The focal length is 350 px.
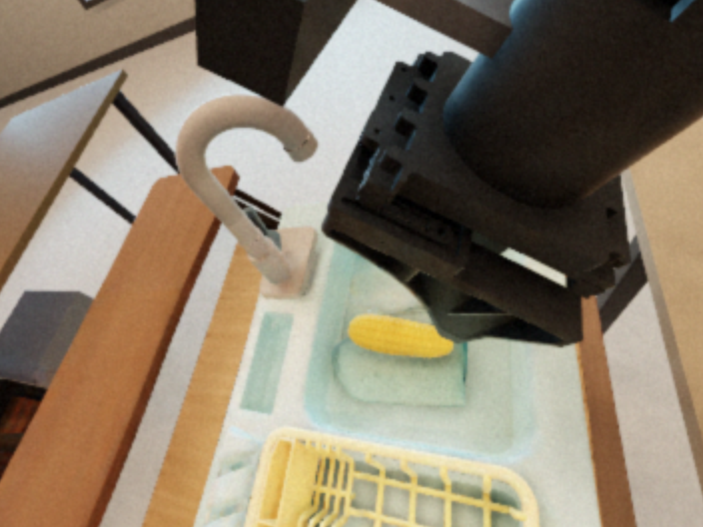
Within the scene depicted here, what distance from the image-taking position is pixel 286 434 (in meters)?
0.26

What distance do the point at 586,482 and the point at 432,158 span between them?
21.5 centimetres

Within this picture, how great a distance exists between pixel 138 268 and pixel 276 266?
214mm

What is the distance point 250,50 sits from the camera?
84mm

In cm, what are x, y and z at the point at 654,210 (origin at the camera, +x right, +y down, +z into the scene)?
(29.8, -5.1, 40.7)

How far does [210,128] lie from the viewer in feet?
0.66

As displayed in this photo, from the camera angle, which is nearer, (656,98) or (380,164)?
(656,98)

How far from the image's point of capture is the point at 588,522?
0.678ft

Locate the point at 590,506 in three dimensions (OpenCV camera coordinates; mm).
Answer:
(129, 136, 210)

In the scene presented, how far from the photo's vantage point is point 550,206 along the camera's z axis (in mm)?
121

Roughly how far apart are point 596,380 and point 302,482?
260mm

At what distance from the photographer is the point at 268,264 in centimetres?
31.1

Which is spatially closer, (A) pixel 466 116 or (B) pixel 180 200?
(A) pixel 466 116

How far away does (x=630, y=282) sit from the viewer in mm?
642

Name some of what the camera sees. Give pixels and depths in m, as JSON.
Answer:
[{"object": "toy sink basin", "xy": [288, 382], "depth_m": 0.291}, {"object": "yellow corn", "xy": [380, 330], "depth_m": 0.312}, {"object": "green cloth", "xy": [360, 378], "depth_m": 0.321}, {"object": "faucet spout", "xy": [256, 110], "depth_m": 0.200}, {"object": "yellow dish rack", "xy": [266, 524], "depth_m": 0.233}]

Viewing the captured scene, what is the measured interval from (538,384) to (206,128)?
0.27m

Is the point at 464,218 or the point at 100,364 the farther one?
the point at 100,364

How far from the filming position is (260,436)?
0.27 metres
